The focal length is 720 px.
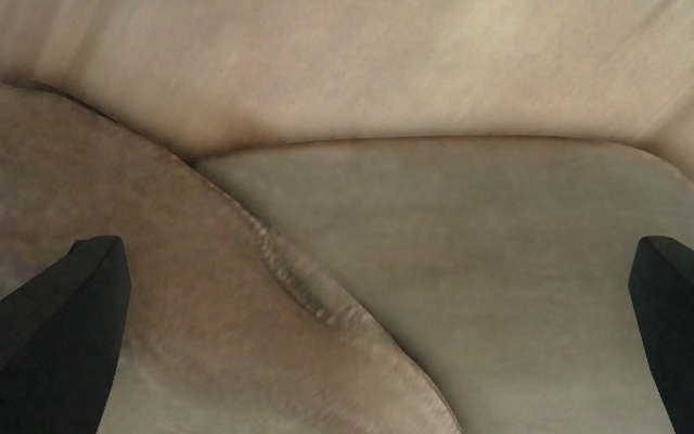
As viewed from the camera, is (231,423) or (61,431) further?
(231,423)

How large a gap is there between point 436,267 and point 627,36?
64mm

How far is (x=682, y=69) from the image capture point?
15.8 cm

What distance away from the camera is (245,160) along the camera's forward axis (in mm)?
169

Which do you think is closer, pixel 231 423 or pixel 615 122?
pixel 231 423

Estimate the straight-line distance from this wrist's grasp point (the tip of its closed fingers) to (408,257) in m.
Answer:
0.047

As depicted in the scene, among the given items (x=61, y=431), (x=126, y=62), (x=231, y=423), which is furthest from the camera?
(x=126, y=62)

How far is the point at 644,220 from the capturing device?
0.519 feet

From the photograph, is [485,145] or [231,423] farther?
[485,145]

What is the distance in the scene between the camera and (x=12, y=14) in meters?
0.154

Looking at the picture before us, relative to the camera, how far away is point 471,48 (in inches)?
6.16

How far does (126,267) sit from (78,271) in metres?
0.014

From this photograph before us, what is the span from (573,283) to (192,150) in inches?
3.67

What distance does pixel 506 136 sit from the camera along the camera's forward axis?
6.58 inches

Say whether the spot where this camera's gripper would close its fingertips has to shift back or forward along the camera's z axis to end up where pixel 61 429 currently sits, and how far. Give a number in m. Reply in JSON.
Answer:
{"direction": "back", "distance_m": 0.023}

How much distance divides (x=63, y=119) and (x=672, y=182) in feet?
0.446

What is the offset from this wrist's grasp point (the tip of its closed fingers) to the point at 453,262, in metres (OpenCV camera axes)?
(0.018, 0.002, 0.045)

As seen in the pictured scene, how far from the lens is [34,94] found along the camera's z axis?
155 mm

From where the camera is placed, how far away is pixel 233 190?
16.7 centimetres

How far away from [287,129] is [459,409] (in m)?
0.075

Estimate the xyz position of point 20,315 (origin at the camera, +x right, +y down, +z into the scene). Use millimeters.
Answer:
(-40, 12, 87)

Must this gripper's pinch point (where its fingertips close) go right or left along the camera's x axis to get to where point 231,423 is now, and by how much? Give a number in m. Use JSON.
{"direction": "left", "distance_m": 0.028}

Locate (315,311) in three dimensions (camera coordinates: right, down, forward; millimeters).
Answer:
(-7, 21, 158)

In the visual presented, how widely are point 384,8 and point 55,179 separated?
3.02 inches

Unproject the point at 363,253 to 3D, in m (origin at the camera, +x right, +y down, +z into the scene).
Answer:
(0.004, 0.008, 0.160)

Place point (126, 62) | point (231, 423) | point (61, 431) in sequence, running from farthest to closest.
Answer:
point (126, 62) > point (231, 423) > point (61, 431)

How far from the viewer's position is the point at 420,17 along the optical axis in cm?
15.3
